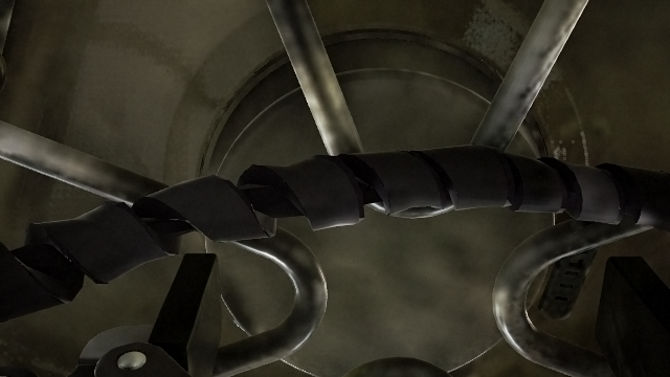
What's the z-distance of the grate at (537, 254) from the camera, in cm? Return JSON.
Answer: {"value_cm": 15.0}
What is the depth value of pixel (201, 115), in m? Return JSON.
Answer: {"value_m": 0.191}
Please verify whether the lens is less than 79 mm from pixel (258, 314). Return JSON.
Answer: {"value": false}
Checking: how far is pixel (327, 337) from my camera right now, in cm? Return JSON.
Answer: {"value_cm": 18.7}
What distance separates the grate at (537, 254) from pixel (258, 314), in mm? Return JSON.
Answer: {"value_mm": 74}
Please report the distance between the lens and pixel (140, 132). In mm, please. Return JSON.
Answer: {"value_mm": 200}
